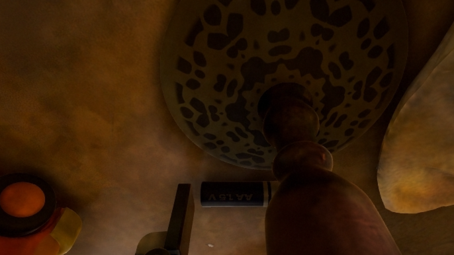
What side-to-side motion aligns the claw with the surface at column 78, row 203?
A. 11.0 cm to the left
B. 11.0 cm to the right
A
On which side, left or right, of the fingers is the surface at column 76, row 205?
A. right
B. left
B
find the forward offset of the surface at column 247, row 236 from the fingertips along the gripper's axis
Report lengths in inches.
0.3 in
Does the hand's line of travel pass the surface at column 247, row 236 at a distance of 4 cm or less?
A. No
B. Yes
A
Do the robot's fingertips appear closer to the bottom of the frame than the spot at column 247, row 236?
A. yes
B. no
B
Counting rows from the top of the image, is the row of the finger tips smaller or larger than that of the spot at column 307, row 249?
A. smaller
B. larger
A
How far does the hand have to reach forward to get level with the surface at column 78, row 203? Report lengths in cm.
0.6 cm
